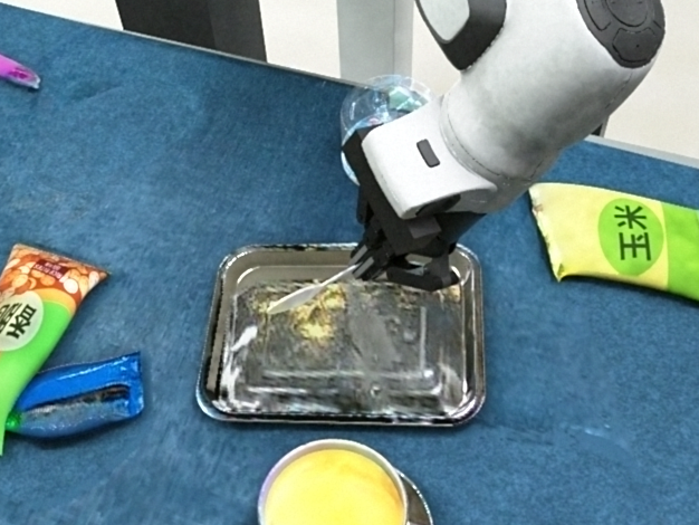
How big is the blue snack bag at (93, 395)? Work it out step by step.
True size ≈ 12.6 cm
Endpoints: (8, 412), (142, 386)
Size in the image = √((142 - 8)² + (412 - 386)²) = 136 px
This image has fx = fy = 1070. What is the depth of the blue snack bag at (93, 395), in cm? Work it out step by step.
Distance from the camera = focal length × true size / size in the image = 1070 × 12.6 / 136 = 99.1 cm
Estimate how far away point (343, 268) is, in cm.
105.1
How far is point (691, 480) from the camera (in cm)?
90.5
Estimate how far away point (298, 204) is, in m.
1.097
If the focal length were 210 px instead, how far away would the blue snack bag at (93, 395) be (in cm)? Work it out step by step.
Distance from the camera = focal length × true size / size in the image = 210 × 12.6 / 136 = 19.5 cm
